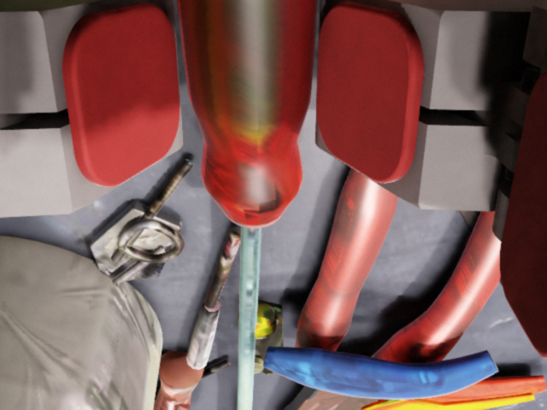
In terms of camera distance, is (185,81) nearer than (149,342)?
Yes

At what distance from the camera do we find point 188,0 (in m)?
0.12

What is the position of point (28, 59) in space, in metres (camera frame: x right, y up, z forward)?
(-0.038, 0.023, 0.094)

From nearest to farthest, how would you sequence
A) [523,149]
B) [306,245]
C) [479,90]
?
[523,149]
[479,90]
[306,245]

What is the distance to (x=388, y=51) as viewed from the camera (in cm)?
10.3

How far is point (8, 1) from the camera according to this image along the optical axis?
10.1 cm

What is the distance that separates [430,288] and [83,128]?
0.467 ft

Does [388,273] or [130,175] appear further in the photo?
[388,273]

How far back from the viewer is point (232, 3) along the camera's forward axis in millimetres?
110

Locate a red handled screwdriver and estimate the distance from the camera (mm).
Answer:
(240, 158), 138 mm

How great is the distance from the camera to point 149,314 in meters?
0.21

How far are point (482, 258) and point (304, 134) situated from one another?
66 millimetres

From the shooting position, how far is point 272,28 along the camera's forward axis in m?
0.11

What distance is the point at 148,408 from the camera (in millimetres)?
195

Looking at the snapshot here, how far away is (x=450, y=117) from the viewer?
10.5 cm

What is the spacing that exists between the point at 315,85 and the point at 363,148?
0.04m

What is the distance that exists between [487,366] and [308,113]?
101 millimetres

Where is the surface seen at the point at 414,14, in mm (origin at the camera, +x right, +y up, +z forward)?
(23, 31, 99)
